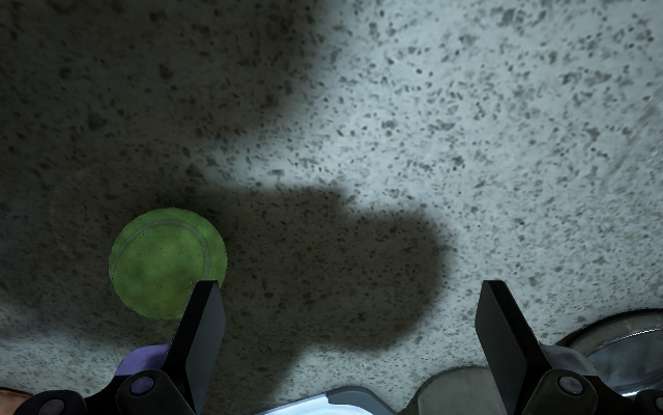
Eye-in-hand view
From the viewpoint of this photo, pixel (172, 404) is 9.5 centimeters away.
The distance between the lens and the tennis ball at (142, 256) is 22.8 centimeters.
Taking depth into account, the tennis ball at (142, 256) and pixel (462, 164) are 18.9 centimeters apart.
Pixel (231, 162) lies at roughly 25.8 centimeters from the camera.
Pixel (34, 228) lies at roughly 28.6 centimeters from the camera.
